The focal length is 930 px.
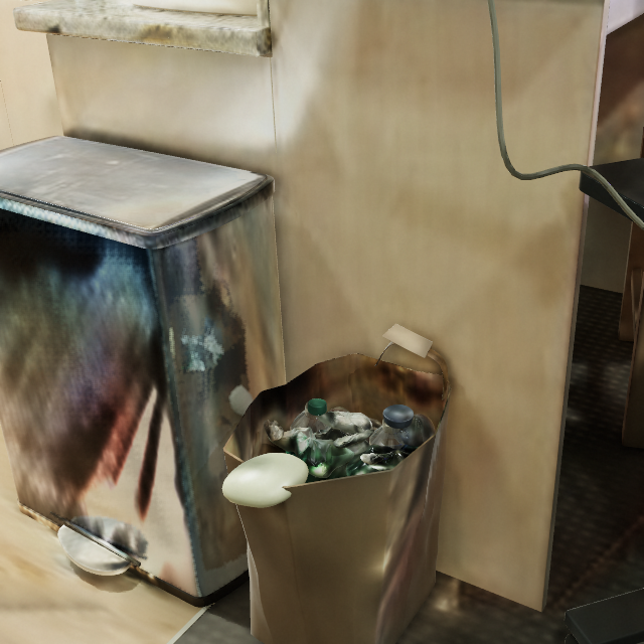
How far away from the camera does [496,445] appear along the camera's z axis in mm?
1358

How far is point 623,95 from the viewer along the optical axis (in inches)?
86.16

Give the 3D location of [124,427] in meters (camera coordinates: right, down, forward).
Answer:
(-0.298, 0.158, 1.395)

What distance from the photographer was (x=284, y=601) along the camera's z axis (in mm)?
1307

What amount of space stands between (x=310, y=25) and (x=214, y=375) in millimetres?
501

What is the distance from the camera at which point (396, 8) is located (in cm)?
115.1

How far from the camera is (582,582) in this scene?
150.4cm

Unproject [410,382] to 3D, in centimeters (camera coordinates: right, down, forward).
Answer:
(13.1, 9.1, 138.2)

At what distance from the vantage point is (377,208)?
4.247 ft

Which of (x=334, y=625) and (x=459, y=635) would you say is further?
(x=459, y=635)

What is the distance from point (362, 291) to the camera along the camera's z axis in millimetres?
1372

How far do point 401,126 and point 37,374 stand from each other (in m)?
0.705

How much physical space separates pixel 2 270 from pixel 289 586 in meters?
0.642

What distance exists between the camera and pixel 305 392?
1.399m

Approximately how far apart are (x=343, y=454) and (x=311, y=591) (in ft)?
0.623

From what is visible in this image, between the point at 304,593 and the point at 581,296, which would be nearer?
the point at 304,593

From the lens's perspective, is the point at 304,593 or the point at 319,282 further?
the point at 319,282
